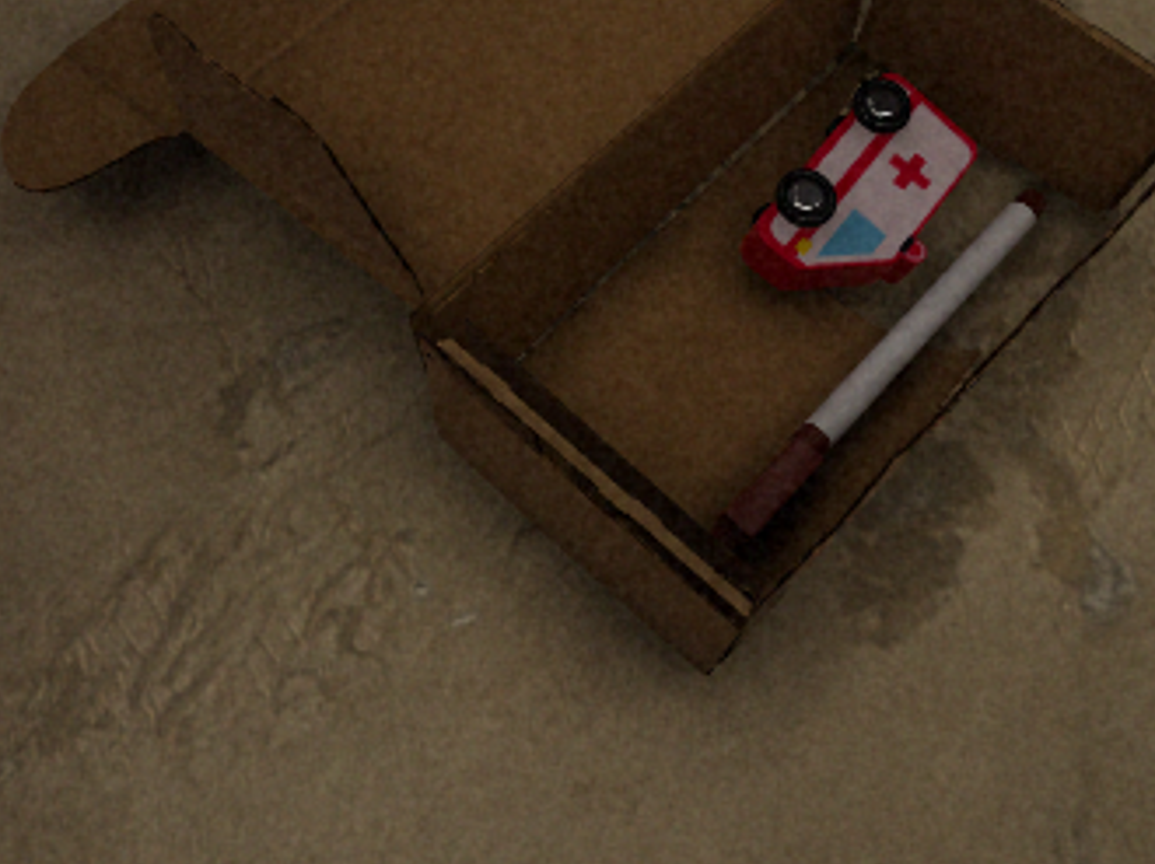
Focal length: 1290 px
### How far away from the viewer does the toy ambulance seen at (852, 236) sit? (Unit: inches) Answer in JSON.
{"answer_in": 13.5}

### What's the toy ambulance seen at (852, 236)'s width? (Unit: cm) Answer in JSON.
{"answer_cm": 4.1}

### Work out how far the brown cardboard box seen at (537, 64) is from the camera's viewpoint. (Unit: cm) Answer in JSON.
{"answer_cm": 33.4}

